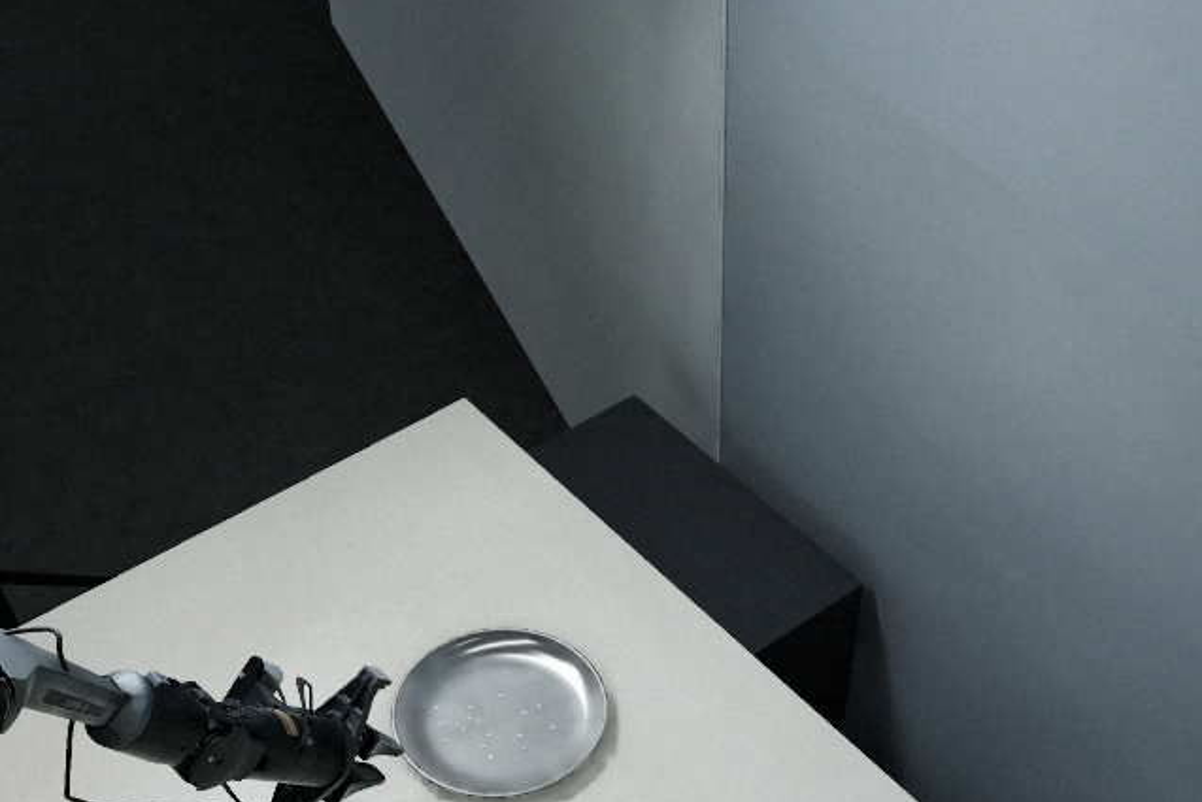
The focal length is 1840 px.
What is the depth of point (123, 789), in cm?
163.1
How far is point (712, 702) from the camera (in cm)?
172.6
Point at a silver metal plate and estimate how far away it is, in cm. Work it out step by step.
Pixel: (482, 746)
Opposite edges: (391, 712), (609, 712)
Span in the image = 609 - 391 = 218 px
Real span ≈ 19.9 cm
Distance = focal length * real span / span in the image = 1840 * 19.9 / 218 = 168.0 cm
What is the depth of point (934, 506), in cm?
195.3
